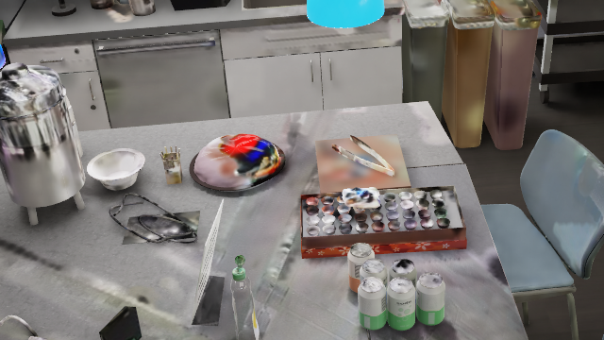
Would a 0.03 metres slot accommodate the green white can seen at (433, 283) widthwise?
A. No B. Yes
A
The steel coffee urn is how far from the camera?
A. 2.2 metres B. 0.8 metres C. 1.1 metres D. 1.6 metres
A
